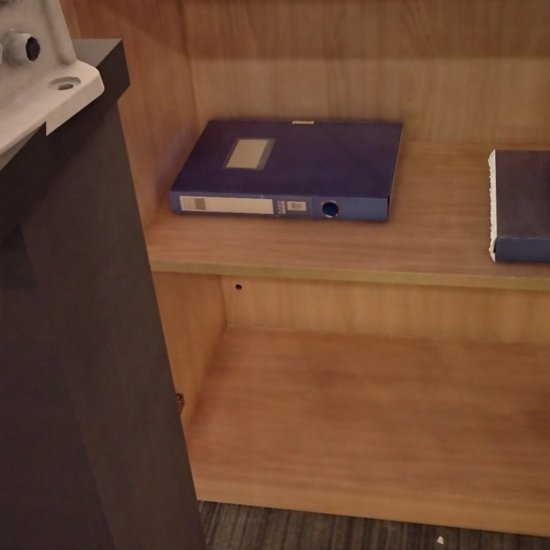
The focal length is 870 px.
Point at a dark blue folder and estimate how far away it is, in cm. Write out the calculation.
Pixel: (235, 170)
Opposite edges: (184, 164), (396, 172)
Size in the image = √((396 − 184)² + (172 − 164)²) = 212 px
Physical size ≈ 32.0 cm
Distance = focal length × physical size / size in the image = 870 × 32.0 / 212 = 131.3 cm
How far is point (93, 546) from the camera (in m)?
0.566
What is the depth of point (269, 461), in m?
1.404
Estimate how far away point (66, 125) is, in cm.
43.0
